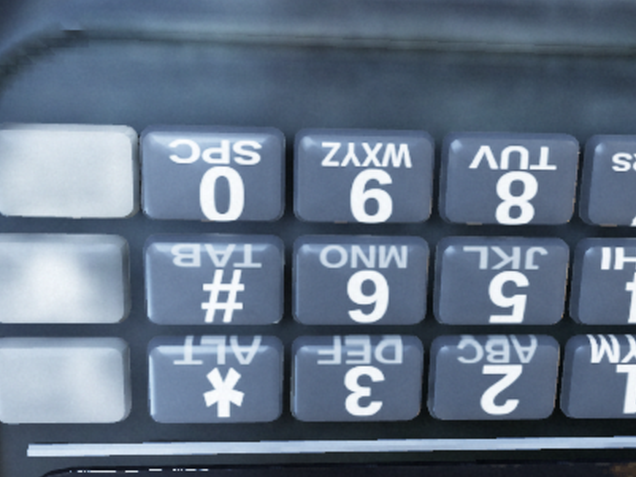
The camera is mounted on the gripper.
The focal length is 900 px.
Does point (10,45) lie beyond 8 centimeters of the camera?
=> no
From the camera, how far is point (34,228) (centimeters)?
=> That's 5.6 centimeters.
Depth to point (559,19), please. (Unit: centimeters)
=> Close to 5.2 centimeters.
